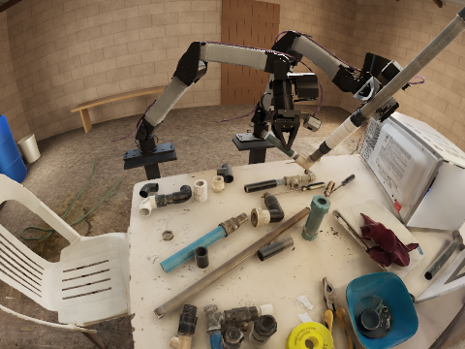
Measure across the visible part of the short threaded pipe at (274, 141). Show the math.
Real span ≈ 11.5 cm
Edges: (261, 132), (297, 157)
Span in pixels = √((297 − 261)² + (157 − 132)²) = 44 px
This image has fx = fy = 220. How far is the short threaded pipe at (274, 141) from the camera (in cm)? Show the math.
Depth = focal length × real span / span in pixels = 220 × 11.5 / 44 = 57.5 cm
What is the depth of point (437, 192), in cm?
42.5
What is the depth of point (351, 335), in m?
0.321
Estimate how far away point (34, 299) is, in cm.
50.3
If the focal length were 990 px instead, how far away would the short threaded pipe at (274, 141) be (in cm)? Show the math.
Depth = focal length × real span / span in pixels = 990 × 11.5 / 44 = 258.8 cm
